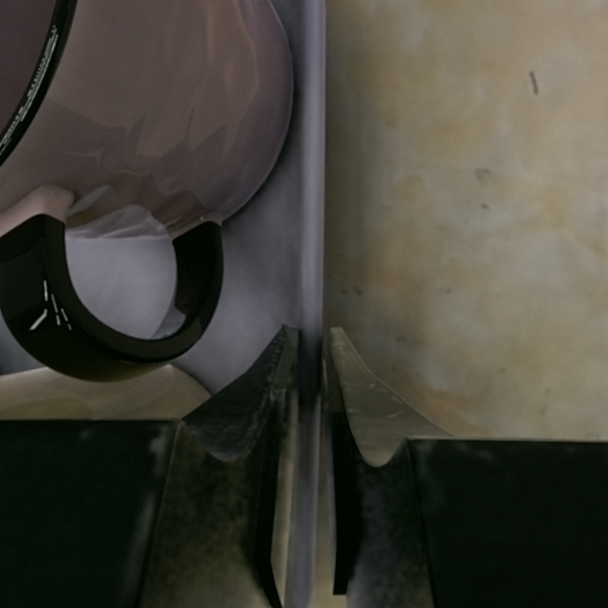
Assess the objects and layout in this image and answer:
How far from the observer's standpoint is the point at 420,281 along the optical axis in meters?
0.178

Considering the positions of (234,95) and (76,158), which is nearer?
(76,158)

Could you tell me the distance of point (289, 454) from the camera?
0.118 metres

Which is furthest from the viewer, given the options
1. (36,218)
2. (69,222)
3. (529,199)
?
(529,199)

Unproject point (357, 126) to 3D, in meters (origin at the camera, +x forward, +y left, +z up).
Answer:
(0.182, -0.018, 0.060)

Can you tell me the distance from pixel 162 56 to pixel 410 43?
11.1 cm

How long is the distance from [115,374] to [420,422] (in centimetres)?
5.7

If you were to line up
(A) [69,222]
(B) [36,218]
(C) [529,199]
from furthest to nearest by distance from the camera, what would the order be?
(C) [529,199]
(A) [69,222]
(B) [36,218]

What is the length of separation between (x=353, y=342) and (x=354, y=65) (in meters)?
0.094

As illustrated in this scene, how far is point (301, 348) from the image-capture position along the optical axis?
0.468 feet

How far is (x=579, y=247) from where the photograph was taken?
0.165m

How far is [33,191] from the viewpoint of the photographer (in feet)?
0.298

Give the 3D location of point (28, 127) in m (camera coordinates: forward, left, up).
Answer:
(0.078, 0.041, 0.026)

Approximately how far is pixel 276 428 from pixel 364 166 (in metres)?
0.117

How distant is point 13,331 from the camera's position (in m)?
0.089

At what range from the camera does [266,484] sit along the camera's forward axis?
0.085 meters

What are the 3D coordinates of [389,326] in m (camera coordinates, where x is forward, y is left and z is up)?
(0.181, -0.029, -0.008)

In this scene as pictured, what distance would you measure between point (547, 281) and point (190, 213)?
112 mm

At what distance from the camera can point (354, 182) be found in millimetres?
183

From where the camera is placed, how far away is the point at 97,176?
98 mm

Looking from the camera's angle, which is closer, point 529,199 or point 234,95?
point 234,95

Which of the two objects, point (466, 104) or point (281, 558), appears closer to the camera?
point (281, 558)

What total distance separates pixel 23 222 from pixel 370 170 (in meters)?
0.119
